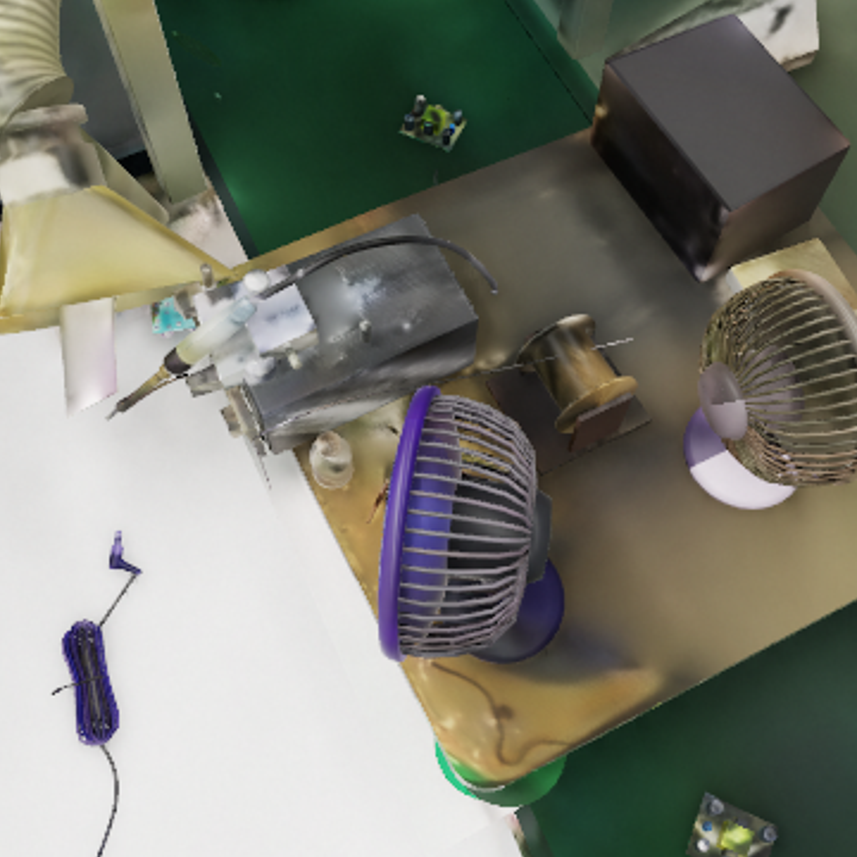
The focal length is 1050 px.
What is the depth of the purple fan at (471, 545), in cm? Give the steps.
Real size: about 13.2 cm
Endpoints: (471, 400), (471, 654)
Size in the image = 654 - 400 = 254 px
Depth = focal length * real size / size in the image = 1050 * 13.2 / 254 = 54.6 cm
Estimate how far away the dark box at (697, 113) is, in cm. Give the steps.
Real size: about 18.4 cm
Endpoints: (645, 46), (789, 233)
Size in the image = sqrt((789 - 645)^2 + (233 - 46)^2) = 236 px
Depth = focal length * real size / size in the image = 1050 * 18.4 / 236 = 81.9 cm
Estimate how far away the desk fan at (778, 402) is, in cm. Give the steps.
Real size: about 13.1 cm
Endpoints: (744, 290), (804, 487)
Size in the image = sqrt((804 - 744)^2 + (487 - 290)^2) = 206 px
Depth = focal length * real size / size in the image = 1050 * 13.1 / 206 = 66.8 cm
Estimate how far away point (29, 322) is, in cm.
75.2
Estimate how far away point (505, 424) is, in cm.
56.2
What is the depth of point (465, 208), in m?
0.850
